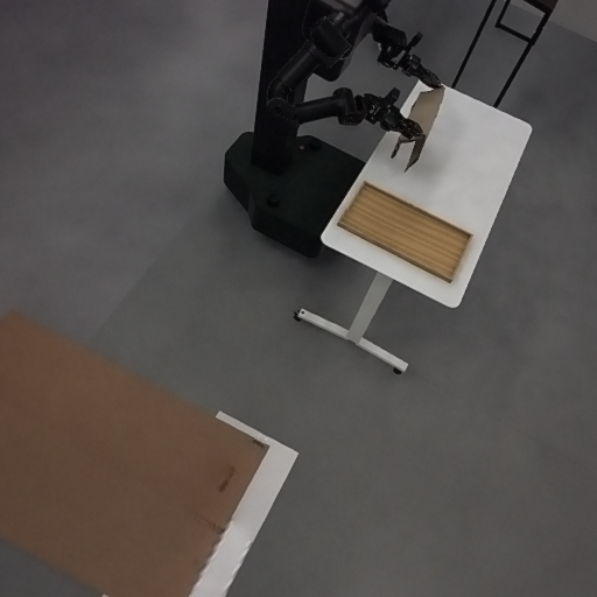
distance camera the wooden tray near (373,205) 239 cm
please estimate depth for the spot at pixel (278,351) 288 cm
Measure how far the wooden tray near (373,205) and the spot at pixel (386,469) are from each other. 120 cm
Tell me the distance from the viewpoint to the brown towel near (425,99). 246 cm
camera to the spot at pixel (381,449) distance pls 271 cm
